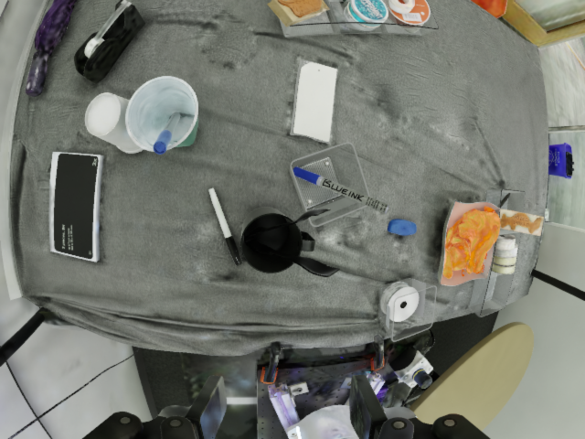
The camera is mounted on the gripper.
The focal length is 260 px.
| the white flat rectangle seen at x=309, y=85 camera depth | 40.8 centimeters |
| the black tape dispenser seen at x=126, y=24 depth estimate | 30.1 centimeters |
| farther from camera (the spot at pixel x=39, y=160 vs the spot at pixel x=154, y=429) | the spot at pixel x=39, y=160 |
